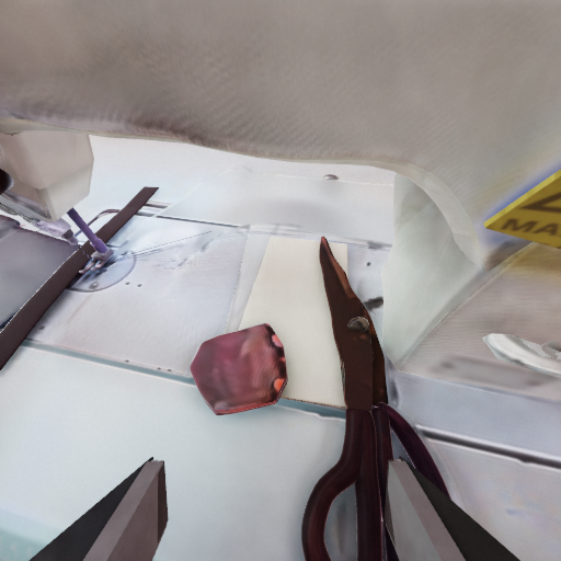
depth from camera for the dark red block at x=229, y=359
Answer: 0.159 meters.
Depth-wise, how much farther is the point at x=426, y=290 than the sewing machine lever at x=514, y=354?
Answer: 0.023 meters.
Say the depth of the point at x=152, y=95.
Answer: 0.077 meters.
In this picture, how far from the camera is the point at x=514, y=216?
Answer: 0.069 meters.
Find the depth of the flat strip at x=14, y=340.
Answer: 0.186 meters.
